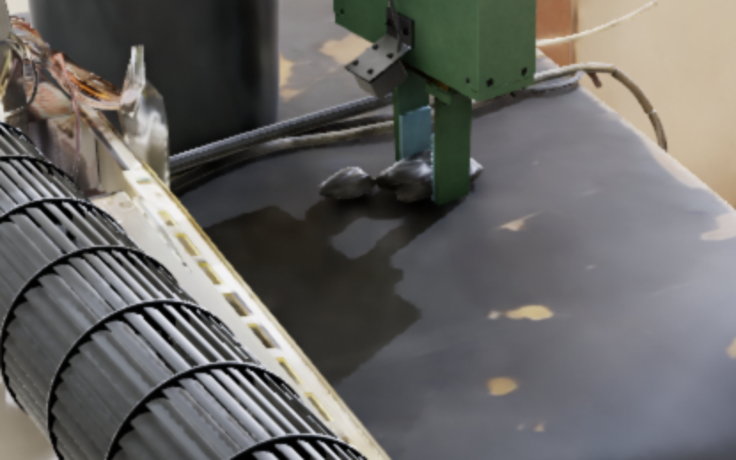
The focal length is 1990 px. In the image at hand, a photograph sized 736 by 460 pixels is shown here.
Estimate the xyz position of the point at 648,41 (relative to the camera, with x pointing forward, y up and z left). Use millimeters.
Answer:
(2562, 242, -361)

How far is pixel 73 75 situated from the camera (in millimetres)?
1182

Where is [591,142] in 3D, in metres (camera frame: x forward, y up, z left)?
(1.321, 0.058, -0.148)

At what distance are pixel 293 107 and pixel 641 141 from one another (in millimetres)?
241

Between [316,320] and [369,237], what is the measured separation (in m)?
0.103

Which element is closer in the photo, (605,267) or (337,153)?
(605,267)

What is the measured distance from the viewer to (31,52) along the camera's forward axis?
3.836 feet

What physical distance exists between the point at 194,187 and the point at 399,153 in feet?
0.438

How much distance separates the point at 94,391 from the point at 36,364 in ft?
0.199

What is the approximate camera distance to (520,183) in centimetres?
127.0

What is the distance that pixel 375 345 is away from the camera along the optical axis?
43.30 inches

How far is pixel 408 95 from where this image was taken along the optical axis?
125.2cm

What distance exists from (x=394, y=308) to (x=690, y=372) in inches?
6.83

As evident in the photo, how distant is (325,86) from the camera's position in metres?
1.410

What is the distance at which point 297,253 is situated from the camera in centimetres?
119.4

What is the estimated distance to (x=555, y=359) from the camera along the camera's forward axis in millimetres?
1084

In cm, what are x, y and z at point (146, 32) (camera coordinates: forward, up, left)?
(124.5, 12.3, 13.9)

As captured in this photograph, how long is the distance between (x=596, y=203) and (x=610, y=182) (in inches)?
1.24

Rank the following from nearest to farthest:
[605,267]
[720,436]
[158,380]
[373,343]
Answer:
[158,380] → [720,436] → [373,343] → [605,267]

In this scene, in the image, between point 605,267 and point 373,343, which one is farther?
point 605,267

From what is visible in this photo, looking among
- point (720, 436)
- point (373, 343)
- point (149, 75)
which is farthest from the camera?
point (149, 75)

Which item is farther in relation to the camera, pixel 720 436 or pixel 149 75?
pixel 149 75

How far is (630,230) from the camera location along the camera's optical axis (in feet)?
3.981
